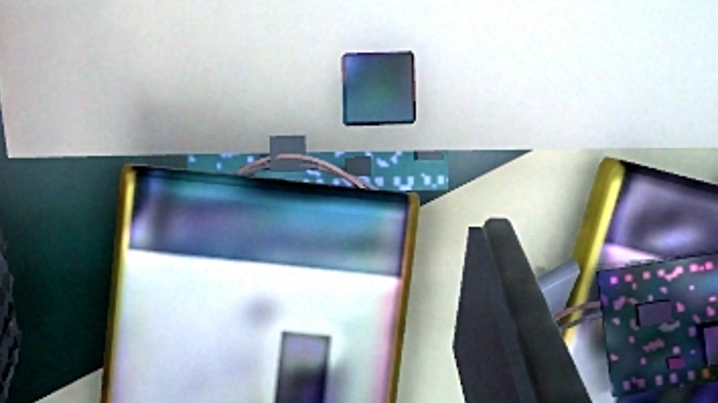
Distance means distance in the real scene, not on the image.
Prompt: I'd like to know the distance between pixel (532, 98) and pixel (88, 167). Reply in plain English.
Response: Best guess: 89 mm.

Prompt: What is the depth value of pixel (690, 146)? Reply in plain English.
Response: Approximately 215 mm.

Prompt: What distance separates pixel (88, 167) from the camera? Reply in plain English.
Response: 208 mm, roughly.

